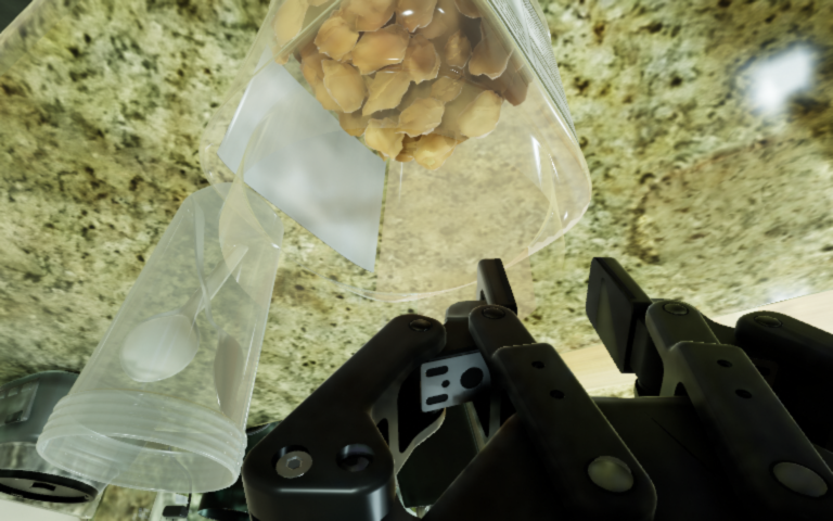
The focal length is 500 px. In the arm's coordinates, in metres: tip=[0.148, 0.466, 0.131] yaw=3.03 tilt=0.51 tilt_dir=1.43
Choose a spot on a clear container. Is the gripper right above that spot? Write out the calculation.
Clear container: pixel (154, 411)
Spot straight below the gripper: (510, 81)
Offset right in the picture ≈ -0.170 m
Offset up in the picture ≈ -0.089 m
Picture right, in the arm's axes = (cos(yaw), sin(yaw)) = (cos(3.03), sin(3.03)) = (-0.994, 0.111)
Picture up, in the arm's axes = (-sin(yaw), cos(yaw)) = (-0.111, -0.994)
Move = offset right · picture right + offset up · picture up = -0.170 · (-0.994, 0.111) + (-0.089) · (-0.111, -0.994) = (0.179, 0.070) m
Goal = tip + move = (0.148, 0.466) + (0.179, 0.070) = (0.327, 0.536) m
Length of the move = √(0.179² + 0.070²) = 0.192 m
Lined up (within 0.02 m)? 0.192 ≥ 0.02, so no
